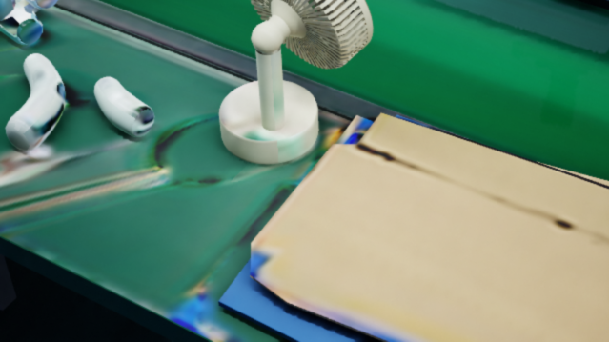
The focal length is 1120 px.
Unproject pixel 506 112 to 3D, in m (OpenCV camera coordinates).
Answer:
(0.228, -0.066, 1.262)

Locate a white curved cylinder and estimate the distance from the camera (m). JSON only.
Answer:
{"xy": [133, 111], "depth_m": 1.231}

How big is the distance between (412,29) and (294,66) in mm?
162

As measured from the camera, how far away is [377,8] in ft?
4.68

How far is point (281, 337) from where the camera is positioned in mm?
1034

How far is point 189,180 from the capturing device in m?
1.20

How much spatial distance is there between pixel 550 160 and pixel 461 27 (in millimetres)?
261

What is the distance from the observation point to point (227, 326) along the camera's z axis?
1046 millimetres

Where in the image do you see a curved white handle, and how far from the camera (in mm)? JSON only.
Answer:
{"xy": [43, 108], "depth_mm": 1241}

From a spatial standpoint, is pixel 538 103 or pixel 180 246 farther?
pixel 538 103

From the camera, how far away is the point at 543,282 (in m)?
1.03

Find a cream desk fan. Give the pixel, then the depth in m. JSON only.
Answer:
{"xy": [270, 134], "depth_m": 1.193}

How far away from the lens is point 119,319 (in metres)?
2.12

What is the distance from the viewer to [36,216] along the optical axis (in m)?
1.17

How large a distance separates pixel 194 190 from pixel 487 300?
343 millimetres

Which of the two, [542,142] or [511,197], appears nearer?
[511,197]

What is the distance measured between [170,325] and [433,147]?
1.100ft

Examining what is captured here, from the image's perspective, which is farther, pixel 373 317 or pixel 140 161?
pixel 140 161

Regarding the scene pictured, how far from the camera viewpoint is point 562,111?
1.26 meters

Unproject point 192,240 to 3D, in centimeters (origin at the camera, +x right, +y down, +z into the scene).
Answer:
(-11.3, 7.0, 113.1)
